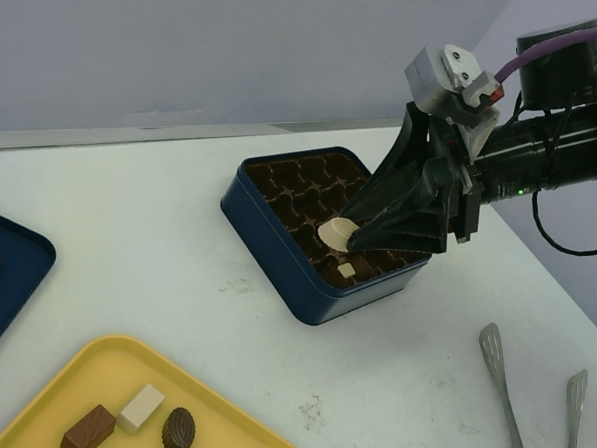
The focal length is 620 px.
- the spot at pixel x=584, y=192 or the dark oval chocolate at x=180, y=425 nearer to camera
- The dark oval chocolate at x=180, y=425 is closest.
- Relative to the camera, is the dark blue box at x=281, y=271 farther off than the white chocolate at x=335, y=233? Write 1 for yes and 0 for no.
- 1
- What's the camera's distance to the spot at pixel x=125, y=370? I need it in centimetres.
- About 50.6cm.
- distance camera the brown rectangular chocolate at x=84, y=428
I need it in centimetres.
- Around 44.4cm.
- What is the depth value of the spot at pixel x=282, y=127? I need it in centimetres.
- About 88.3cm.
- Would you say the spot at pixel x=276, y=363 is behind the spot at pixel x=519, y=47, depth-wise, from the camera's view? Write 1 for yes and 0 for no.
- 1
- Depth to the spot at pixel x=69, y=7, please. I need it in centimetres.
- 57.5cm.
- What distance separates the spot at pixel x=381, y=360 from the camera? I need it in centimetres.
- I'd say 64.5cm.
